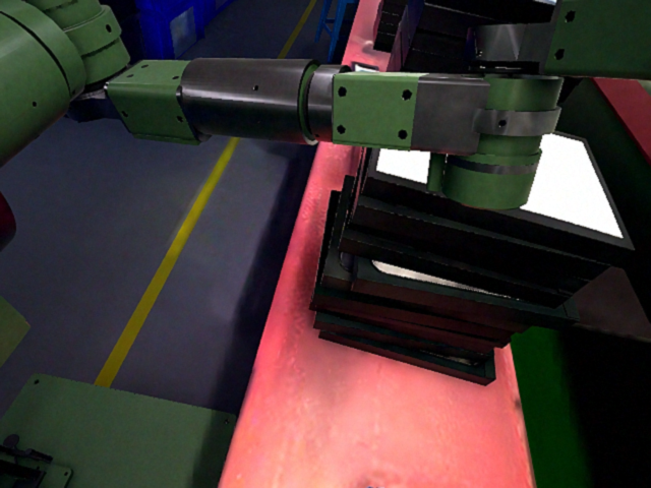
[request] Nearer to camera: the spot at pixel [253, 306], or the black tray at [402, 311]?
[reply] Of the spot at pixel [253, 306] and the black tray at [402, 311], nearest the camera position is the black tray at [402, 311].
[request] Is it the spot at pixel [80, 237] or the spot at pixel [463, 207] that's farther from the camera?
[reply] Checking the spot at pixel [80, 237] against the spot at pixel [463, 207], the farther from the camera turns out to be the spot at pixel [80, 237].
[request] Depth-wise, which is further back, the spot at pixel [307, 206] or the spot at pixel [561, 150]?
[reply] Out of the spot at pixel [307, 206] and the spot at pixel [561, 150], the one further from the camera is the spot at pixel [307, 206].
[request] what depth is the spot at pixel [626, 390] at
In inches, please.
[reply] The distance between the lens and the spot at pixel [626, 390] is 25.0 inches.
[request] What's the depth of the spot at pixel [45, 51] in this frame in inches?
[reply] Seen from the camera, the spot at pixel [45, 51] lies at a depth of 10.7 inches.
[request] Please give distance of the black tray at [402, 311] from the spot at pixel [45, 51]. In inches, please.
[reply] Between the black tray at [402, 311] and the spot at pixel [45, 51], the distance is 17.9 inches.
